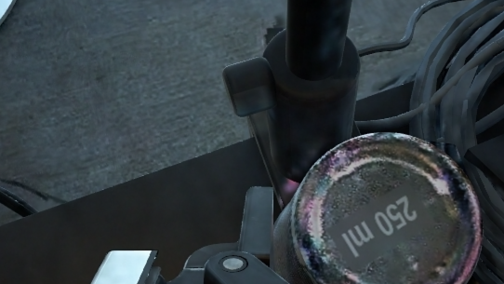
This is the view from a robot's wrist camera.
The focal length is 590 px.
From the fingertips, how far forward (along the gripper axis) is the spot at x=326, y=14? Measure in centimeters. Round it.
Answer:
2
Horizontal and vertical move so the jaws point at the spot at x=326, y=14? Measure in centimeters. Round it.
Answer:
left by 3, then up by 5
distance left right from fingers to the spot at x=278, y=111? Measure in centimeters. Round it.
Answer:
left by 4
